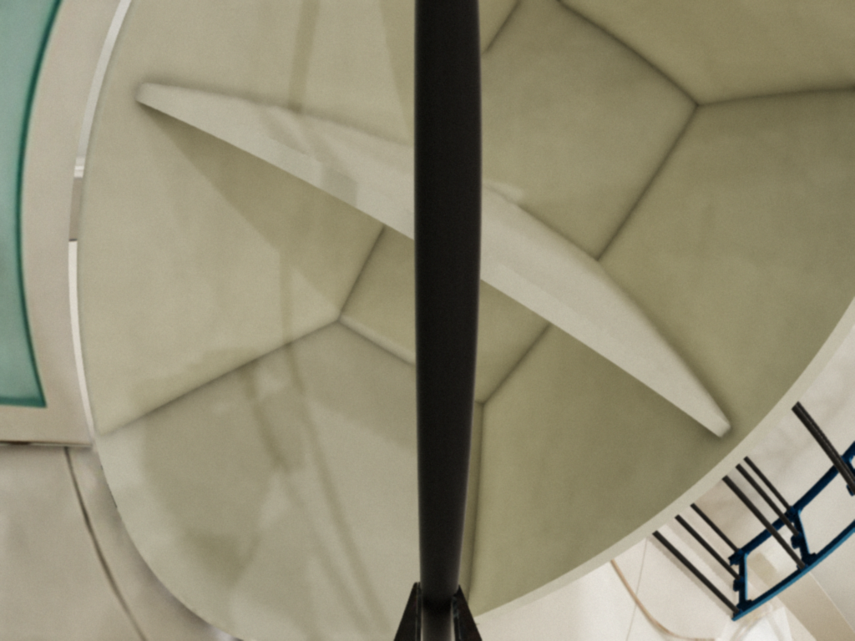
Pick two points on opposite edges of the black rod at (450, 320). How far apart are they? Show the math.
Actual span ~ 1.0 cm
Opposite edges: (415, 320), (478, 320)
Apparent span = 478 - 415 = 63 px
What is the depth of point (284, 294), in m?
0.330
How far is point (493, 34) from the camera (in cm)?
30.8
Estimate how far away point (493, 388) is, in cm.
48.8
